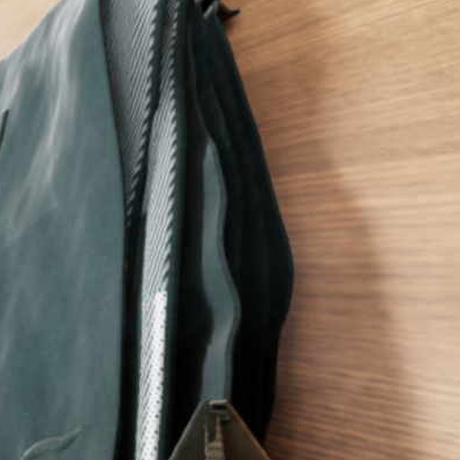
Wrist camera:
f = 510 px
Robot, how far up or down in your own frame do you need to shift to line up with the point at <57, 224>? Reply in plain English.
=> 0.3 inches up relative to the gripper axis.
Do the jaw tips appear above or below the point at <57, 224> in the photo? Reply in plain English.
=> The jaw tips appear below the point at <57, 224> in the photo.
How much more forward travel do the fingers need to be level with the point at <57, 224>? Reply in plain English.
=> The point at <57, 224>: 3.7 inches.
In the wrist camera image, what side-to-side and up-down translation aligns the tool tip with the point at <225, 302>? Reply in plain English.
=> The offset is 0.2 inches to the right and 0.2 inches up.
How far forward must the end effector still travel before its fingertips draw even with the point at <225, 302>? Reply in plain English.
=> Around 1.5 inches to go.
